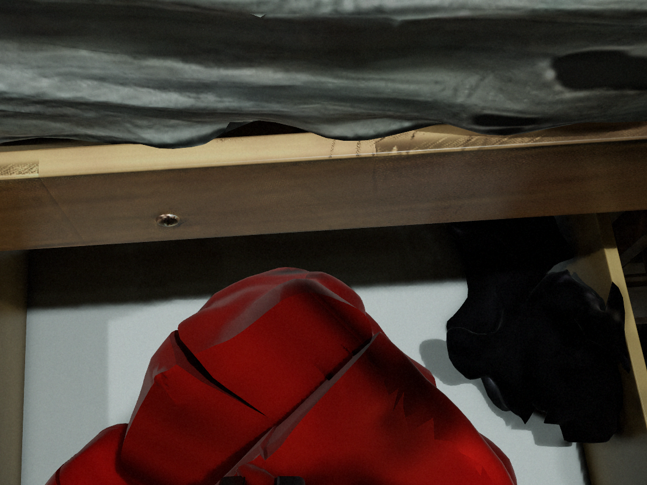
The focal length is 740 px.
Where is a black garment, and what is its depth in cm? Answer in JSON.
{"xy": [516, 361], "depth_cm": 70.4}
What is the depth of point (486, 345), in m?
0.699
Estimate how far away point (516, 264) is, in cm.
76.0
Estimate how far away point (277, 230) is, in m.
0.524
